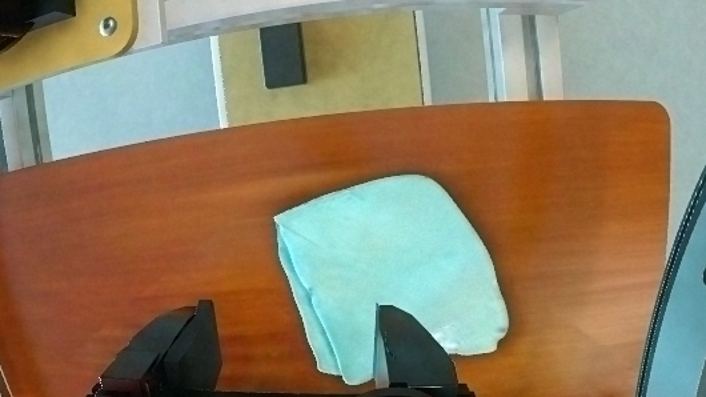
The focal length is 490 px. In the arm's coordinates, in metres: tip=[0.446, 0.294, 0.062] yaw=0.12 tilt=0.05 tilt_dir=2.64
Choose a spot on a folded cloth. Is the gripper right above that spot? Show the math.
Folded cloth: pixel (319, 249)
Spot straight below the gripper: (324, 249)
Offset right in the picture ≈ -0.003 m
Offset up in the picture ≈ 0.000 m
Picture right, in the arm's axes = (cos(yaw), sin(yaw)) = (cos(0.12), sin(0.12)) = (0.993, 0.120)
Picture up, in the arm's axes = (-sin(yaw), cos(yaw)) = (-0.120, 0.993)
Move = offset right × picture right + offset up × picture up = -0.003 × (0.993, 0.120) + 0.000 × (-0.120, 0.993) = (-0.003, 0.000) m
Goal = tip + move = (0.446, 0.294) + (-0.003, 0.000) = (0.443, 0.294) m
Distance to move = √((-0.003)² + 0.000²) = 0.003 m
Lined up (within 0.02 m)? 0.003 < 0.02, so yes
